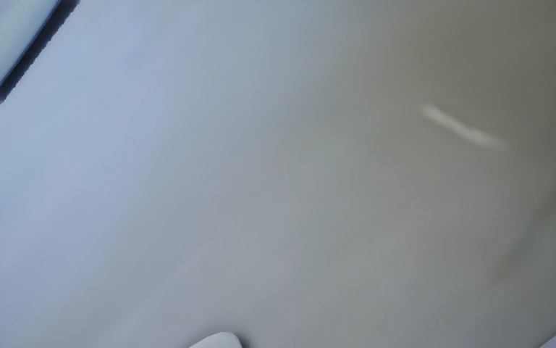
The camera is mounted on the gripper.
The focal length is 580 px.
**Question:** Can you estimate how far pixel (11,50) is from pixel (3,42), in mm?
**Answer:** 6 mm

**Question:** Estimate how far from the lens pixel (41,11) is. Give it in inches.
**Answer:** 10.7 in

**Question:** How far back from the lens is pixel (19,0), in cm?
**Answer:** 27.7 cm

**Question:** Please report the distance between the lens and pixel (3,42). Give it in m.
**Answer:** 0.273 m

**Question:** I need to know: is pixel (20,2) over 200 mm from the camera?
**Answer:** yes

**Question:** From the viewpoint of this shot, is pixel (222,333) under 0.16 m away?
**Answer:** no

